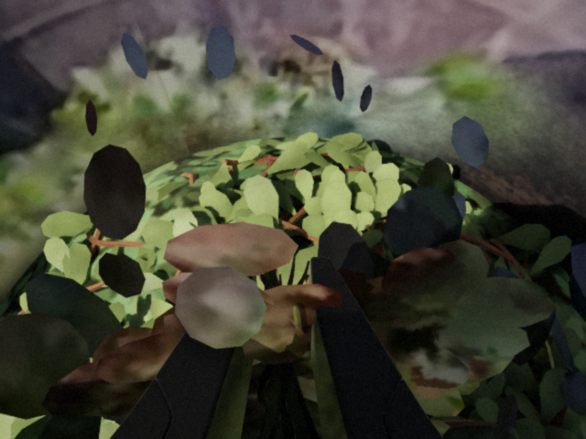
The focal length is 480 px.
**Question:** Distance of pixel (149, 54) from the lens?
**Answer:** Pixel (149, 54) sits about 205 millimeters away.

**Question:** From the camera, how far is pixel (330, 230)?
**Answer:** 125 millimeters, roughly.

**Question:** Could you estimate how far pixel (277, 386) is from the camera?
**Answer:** I'd estimate 93 millimeters.

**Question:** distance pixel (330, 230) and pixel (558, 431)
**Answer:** Estimated: 107 millimeters.

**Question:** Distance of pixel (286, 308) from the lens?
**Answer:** About 88 millimeters.

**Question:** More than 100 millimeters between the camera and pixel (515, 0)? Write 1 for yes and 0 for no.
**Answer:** 1

